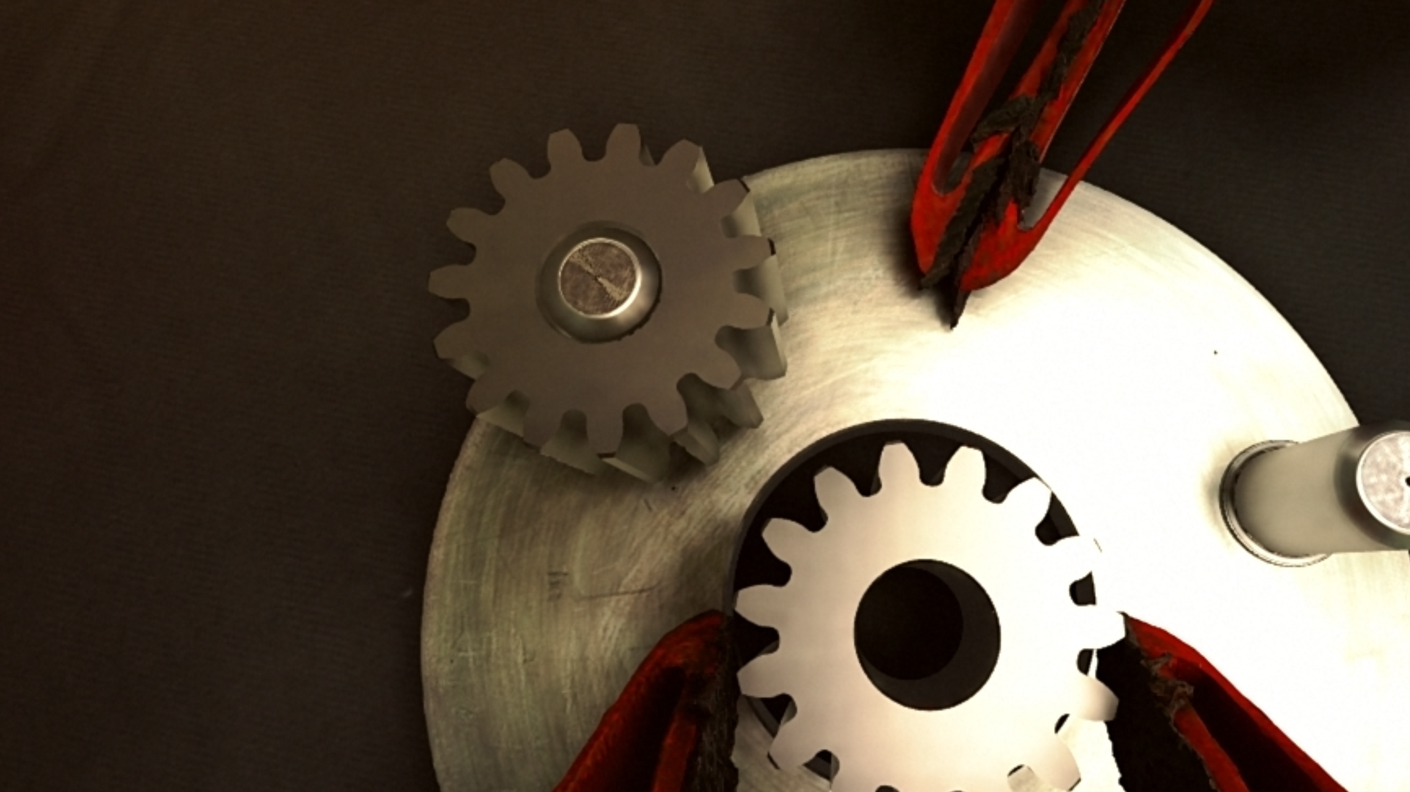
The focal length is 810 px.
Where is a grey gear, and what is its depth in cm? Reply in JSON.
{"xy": [688, 227], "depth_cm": 9.7}
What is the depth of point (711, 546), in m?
0.114
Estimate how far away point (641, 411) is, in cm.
9.7
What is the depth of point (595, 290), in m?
0.095
